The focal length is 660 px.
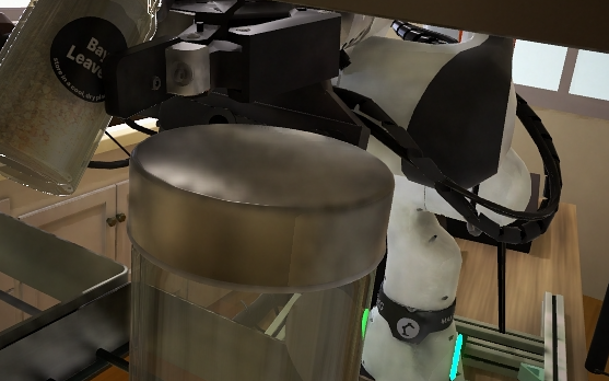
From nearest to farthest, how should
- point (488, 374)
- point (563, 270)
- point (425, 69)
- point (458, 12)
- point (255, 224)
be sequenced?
point (458, 12), point (255, 224), point (425, 69), point (488, 374), point (563, 270)

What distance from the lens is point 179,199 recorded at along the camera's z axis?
9.4 centimetres

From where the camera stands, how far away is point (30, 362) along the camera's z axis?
184 mm

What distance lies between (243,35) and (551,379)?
40.62 inches

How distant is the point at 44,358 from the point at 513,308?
1322 mm

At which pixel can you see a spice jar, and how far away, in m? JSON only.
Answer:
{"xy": [33, 97], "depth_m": 0.208}

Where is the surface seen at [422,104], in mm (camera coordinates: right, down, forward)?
(76, -55, 427)

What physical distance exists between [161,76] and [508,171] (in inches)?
28.06

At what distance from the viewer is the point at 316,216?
0.093 meters

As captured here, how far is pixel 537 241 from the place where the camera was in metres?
1.730

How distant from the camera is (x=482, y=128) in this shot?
0.422 meters

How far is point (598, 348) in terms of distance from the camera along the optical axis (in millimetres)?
1181

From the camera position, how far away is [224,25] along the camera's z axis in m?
0.273

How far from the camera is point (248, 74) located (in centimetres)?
25.0

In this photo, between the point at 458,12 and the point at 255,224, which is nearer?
the point at 458,12

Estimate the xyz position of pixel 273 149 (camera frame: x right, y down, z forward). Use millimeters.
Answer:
(-5, -7, 117)

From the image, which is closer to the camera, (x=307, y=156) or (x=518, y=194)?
(x=307, y=156)

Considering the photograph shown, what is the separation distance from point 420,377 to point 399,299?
128 mm
